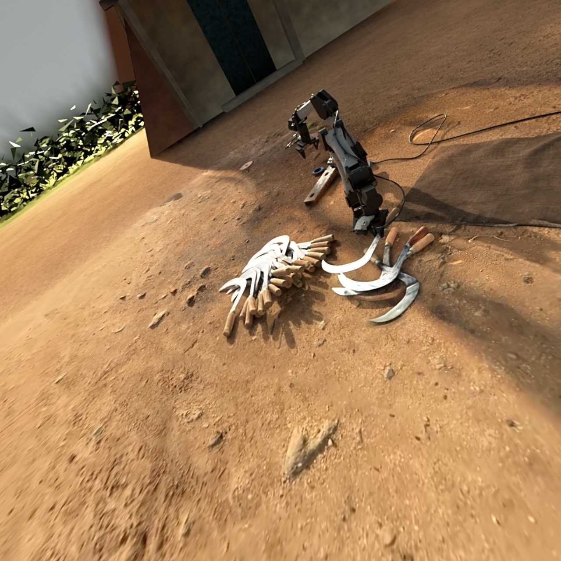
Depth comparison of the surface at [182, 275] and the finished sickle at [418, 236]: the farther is the surface at [182, 275].
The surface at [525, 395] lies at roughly 0.74 meters from the camera.
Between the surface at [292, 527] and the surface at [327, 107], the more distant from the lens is the surface at [327, 107].
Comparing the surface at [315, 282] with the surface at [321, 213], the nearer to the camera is the surface at [315, 282].
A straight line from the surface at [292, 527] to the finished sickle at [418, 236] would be 1.02 meters long.
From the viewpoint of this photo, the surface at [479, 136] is 1.64 meters away.
